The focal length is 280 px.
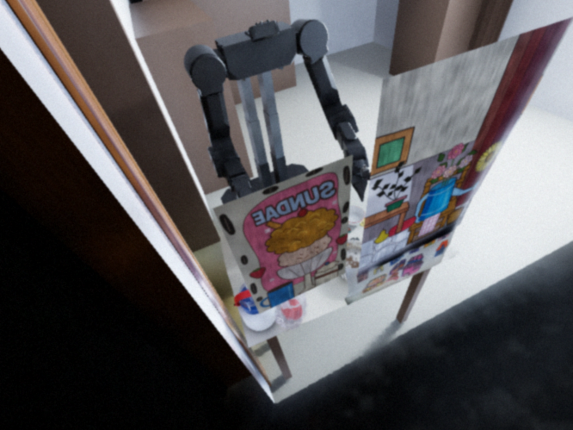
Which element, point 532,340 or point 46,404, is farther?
point 532,340

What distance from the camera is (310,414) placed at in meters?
1.23

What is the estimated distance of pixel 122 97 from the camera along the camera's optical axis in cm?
109.9

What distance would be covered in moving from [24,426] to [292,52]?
1.11 meters

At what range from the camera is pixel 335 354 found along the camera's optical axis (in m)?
1.37

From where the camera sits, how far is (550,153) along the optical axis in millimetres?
2078

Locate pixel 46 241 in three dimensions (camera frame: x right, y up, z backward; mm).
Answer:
(-395, -42, -465)

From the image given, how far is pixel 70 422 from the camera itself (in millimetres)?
414

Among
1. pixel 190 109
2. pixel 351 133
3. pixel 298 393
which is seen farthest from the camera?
pixel 190 109

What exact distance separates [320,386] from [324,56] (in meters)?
1.38

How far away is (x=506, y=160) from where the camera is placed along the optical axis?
2.08m

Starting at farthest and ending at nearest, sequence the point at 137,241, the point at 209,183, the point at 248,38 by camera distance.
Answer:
the point at 209,183 > the point at 248,38 > the point at 137,241

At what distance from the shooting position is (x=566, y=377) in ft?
3.99

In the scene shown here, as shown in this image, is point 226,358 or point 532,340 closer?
point 226,358

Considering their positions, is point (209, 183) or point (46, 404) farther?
point (209, 183)

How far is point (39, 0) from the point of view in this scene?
832mm

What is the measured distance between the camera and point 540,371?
123.8 centimetres

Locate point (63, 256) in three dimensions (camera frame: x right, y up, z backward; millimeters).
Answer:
(-391, -71, -495)

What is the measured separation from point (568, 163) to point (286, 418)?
243.6 centimetres

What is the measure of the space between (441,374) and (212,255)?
133.8cm

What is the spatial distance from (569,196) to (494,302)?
3.295 ft

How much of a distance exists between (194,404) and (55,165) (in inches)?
33.38

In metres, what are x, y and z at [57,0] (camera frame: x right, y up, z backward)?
(-0.718, 0.672, -0.847)
